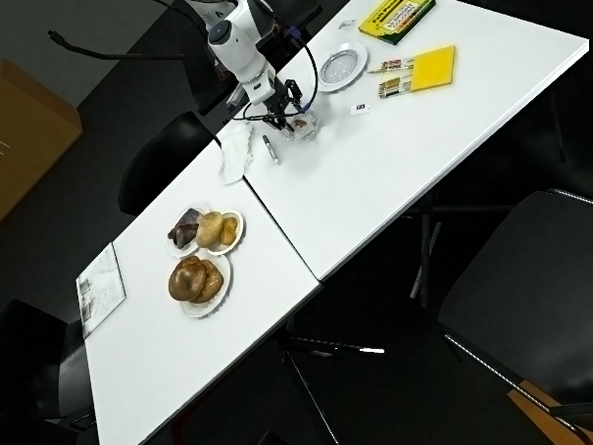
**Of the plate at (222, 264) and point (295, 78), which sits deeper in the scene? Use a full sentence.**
Between point (295, 78) and the plate at (222, 264), the one that lies farther from the camera is point (295, 78).

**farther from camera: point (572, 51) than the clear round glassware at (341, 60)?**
Nope

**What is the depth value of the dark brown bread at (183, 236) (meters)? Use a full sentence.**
In this image, the depth of the dark brown bread at (183, 236) is roughly 1.28m.

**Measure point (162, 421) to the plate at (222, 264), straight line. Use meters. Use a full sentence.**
As the crow flies, point (162, 421) to the plate at (222, 264) is 0.41m.

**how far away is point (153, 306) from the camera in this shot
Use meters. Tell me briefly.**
Point (153, 306) lies at roughly 1.25m from the camera.

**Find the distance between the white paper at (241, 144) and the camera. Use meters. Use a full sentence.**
The white paper at (241, 144) has a depth from the camera of 1.36m.

